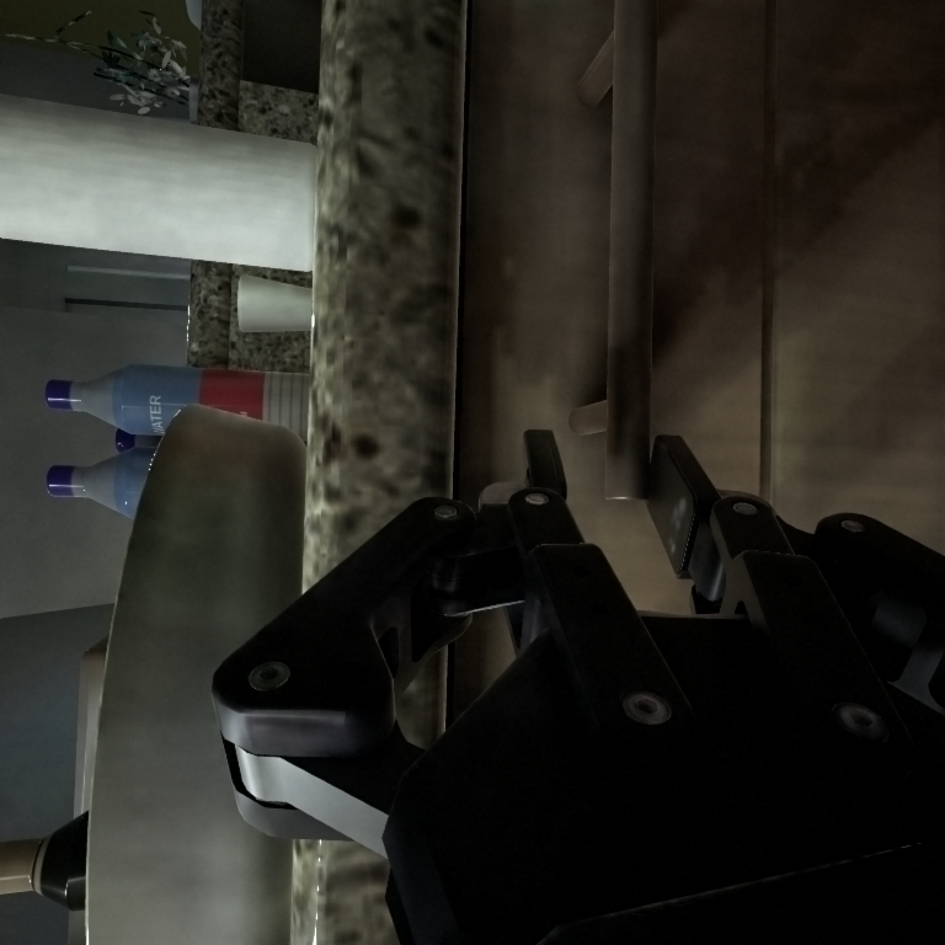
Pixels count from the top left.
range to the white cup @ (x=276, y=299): 0.531 metres.
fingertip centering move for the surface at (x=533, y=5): Left 0.017 metres and up 0.119 metres.
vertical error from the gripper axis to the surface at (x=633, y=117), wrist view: Up 0.085 metres.
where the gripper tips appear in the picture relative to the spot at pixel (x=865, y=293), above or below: Below.
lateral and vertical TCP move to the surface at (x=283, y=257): Left 0.177 metres and up 0.010 metres.
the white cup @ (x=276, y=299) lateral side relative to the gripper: Left.
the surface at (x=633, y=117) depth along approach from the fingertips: 0.043 metres.
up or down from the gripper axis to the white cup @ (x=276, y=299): Down.
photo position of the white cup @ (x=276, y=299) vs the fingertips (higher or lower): Higher.
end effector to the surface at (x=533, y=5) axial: 0.098 metres.
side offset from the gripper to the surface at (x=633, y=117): Right 0.008 metres.
